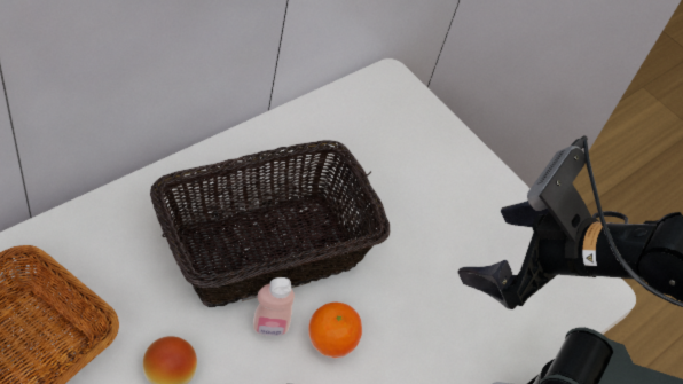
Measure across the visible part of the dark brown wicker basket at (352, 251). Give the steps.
Physical size ≈ 30.0 cm
Edge pixels: (169, 247), (374, 190)
Size in the image = √((374 − 169)² + (247 − 190)²) = 213 px
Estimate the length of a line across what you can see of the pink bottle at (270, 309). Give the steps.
Physical size ≈ 4.8 cm
Edge pixels: (256, 307), (292, 313)
Size in the image = √((292 − 256)² + (313 − 307)²) = 36 px
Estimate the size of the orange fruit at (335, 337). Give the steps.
Physical size ≈ 7.4 cm
Edge pixels: (335, 301), (335, 357)
Size in the image = 357 − 301 = 56 px
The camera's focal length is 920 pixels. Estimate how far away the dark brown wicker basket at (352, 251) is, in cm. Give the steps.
Depth = focal length × physical size / size in the image = 920 × 30.0 / 213 = 129.6 cm
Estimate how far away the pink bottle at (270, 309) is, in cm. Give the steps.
Depth = focal length × physical size / size in the image = 920 × 4.8 / 36 = 122.7 cm
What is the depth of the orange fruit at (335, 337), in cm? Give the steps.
Depth = focal length × physical size / size in the image = 920 × 7.4 / 56 = 121.6 cm
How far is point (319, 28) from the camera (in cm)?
141.9
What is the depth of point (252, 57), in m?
1.364
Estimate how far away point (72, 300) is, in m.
1.185
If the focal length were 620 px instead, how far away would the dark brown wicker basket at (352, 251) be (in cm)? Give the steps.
Depth = focal length × physical size / size in the image = 620 × 30.0 / 213 = 87.3 cm
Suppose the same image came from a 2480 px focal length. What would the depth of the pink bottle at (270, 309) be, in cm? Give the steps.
Depth = focal length × physical size / size in the image = 2480 × 4.8 / 36 = 330.7 cm
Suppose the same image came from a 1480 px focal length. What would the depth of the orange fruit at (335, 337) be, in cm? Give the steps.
Depth = focal length × physical size / size in the image = 1480 × 7.4 / 56 = 195.6 cm
